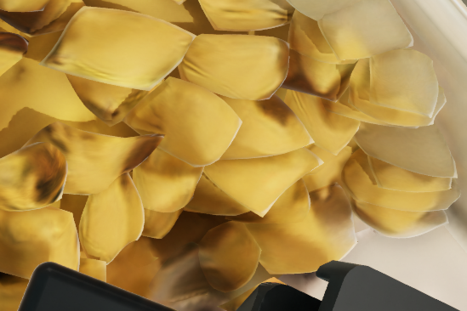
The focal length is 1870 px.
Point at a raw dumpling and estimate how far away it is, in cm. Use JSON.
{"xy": [99, 47], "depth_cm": 51.4}
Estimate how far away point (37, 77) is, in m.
0.54
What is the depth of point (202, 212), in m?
0.55
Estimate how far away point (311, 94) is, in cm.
53.1
